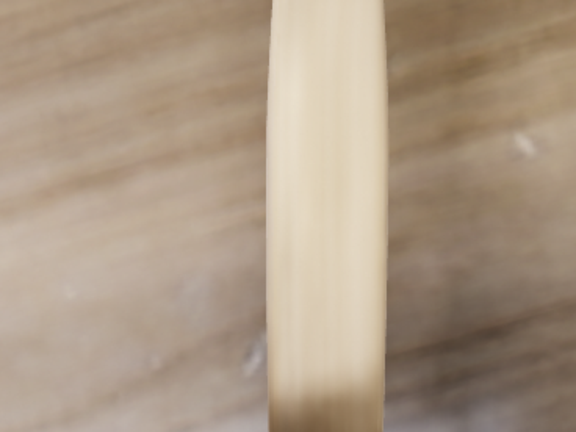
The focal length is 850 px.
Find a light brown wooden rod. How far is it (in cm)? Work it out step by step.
Position in the image: (304, 362)
Edge pixels: (266, 297), (386, 297)
Apparent size = 386 - 266 = 120 px
True size ≈ 1.4 cm
Distance from the camera = focal length × true size / apparent size = 850 × 1.4 / 120 = 9.9 cm
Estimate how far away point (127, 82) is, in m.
0.166
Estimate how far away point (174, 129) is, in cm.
16.7
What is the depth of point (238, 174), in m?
0.167
